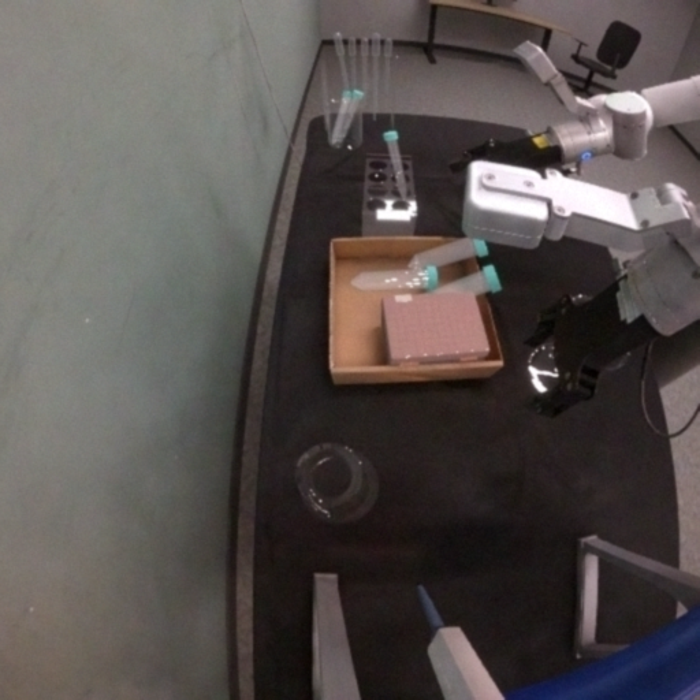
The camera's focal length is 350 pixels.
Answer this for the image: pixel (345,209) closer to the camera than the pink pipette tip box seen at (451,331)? no
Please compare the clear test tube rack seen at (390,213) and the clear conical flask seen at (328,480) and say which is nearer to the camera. the clear conical flask
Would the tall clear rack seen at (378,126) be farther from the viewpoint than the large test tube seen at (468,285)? yes
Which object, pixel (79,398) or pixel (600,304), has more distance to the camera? pixel (79,398)
